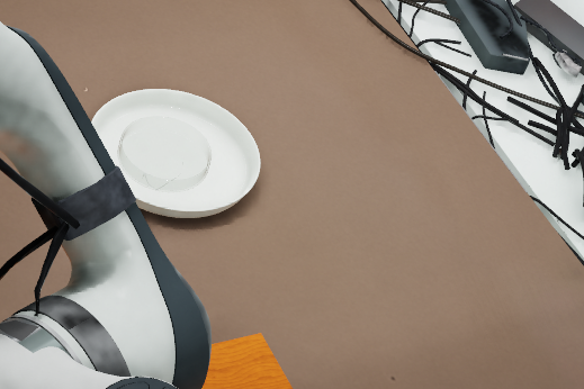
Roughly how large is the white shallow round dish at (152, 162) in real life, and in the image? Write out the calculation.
Physical size ≈ 10.1 cm
Edges: (119, 142), (209, 165)
Size in the image = √((209 − 119)² + (165 − 142)²) = 93 px
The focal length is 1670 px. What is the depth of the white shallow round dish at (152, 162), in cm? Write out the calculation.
Distance from the camera = focal length × physical size / size in the image = 1670 × 10.1 / 93 = 181.4 cm
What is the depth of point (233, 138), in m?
1.823
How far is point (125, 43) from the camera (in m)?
1.901
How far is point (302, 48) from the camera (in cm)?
198.1
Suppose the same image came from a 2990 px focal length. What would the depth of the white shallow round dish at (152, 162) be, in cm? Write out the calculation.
Distance from the camera = focal length × physical size / size in the image = 2990 × 10.1 / 93 = 324.7 cm
